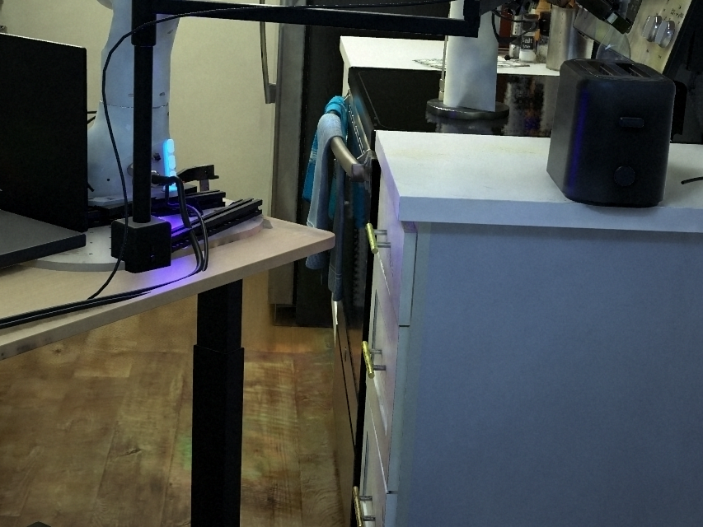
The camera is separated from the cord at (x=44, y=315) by one hundred fifty-seven centimetres.
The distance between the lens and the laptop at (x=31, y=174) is one hundred eighty-eight centimetres.
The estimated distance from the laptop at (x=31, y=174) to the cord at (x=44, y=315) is thirty-eight centimetres.
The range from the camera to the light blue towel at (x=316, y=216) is two hundred seventy-eight centimetres.
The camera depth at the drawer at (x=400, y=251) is one hundred ninety-eight centimetres.
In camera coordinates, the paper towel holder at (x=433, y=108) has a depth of two hundred fifty-five centimetres.
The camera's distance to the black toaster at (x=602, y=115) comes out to one hundred eighty-seven centimetres.
